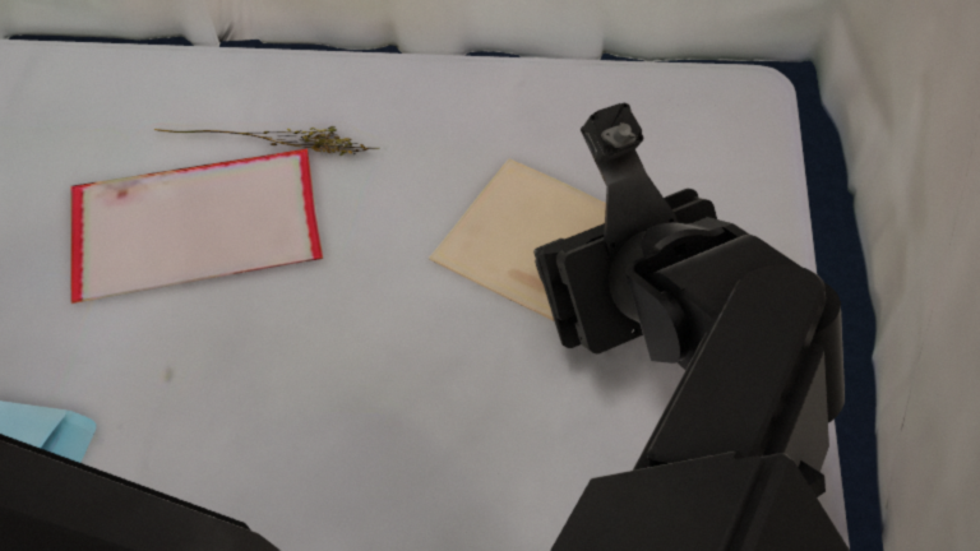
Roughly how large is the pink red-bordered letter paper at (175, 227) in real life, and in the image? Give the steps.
Physical size ≈ 17.1 cm
Edges: (70, 244), (315, 206)
Apparent size = √((315 - 70)² + (244 - 206)²) = 248 px
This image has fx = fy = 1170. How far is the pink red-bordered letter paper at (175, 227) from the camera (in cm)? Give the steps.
Depth = focal length × physical size / apparent size = 1170 × 17.1 / 248 = 80.7 cm
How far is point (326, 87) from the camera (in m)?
0.907
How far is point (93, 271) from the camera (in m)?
0.798
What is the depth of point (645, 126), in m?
0.873
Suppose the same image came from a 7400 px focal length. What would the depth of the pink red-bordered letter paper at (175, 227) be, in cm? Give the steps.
Depth = focal length × physical size / apparent size = 7400 × 17.1 / 248 = 510.2 cm
